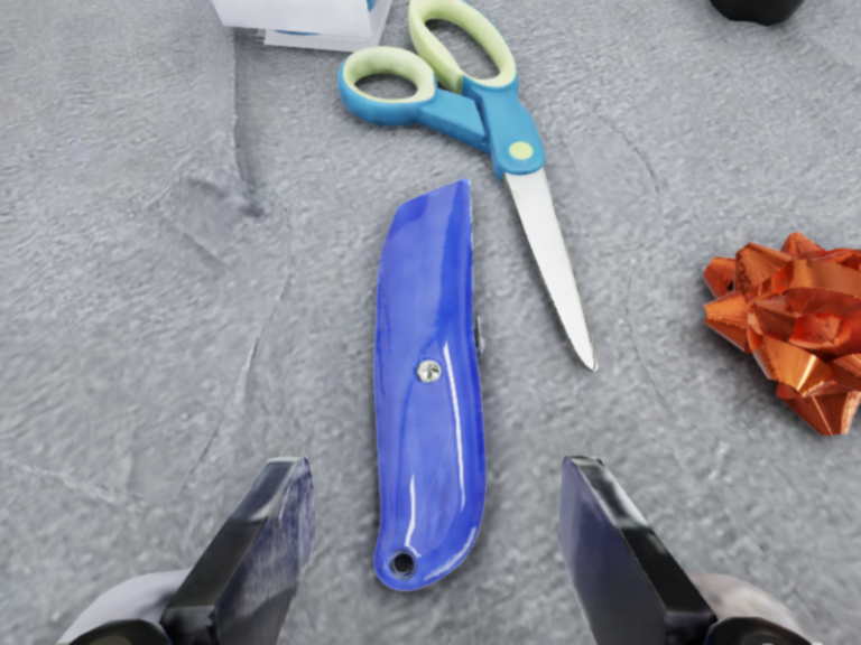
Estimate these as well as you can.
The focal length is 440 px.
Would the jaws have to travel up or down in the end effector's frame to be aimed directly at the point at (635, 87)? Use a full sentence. To aim directly at the point at (635, 87), the end effector must shift, in its own frame, up.
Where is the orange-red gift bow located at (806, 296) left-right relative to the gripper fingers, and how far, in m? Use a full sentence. Taken left-right from the claw, the orange-red gift bow located at (806, 296) is located 0.127 metres to the right.
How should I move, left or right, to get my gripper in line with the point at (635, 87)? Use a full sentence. From the hand's current position, the point at (635, 87) is to the right.
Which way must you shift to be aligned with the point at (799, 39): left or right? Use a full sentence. Relative to the gripper, the point at (799, 39) is on the right.
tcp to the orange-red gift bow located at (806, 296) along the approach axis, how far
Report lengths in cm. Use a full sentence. Looking down the gripper's axis, the fingertips are behind the orange-red gift bow located at (806, 296) by 6.6 centimetres.
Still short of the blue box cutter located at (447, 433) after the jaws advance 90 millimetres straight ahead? no
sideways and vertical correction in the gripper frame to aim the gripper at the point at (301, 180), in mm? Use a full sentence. The in-plane displacement from the gripper axis to the point at (301, 180) amounts to 56 millimetres to the left and 75 millimetres up.
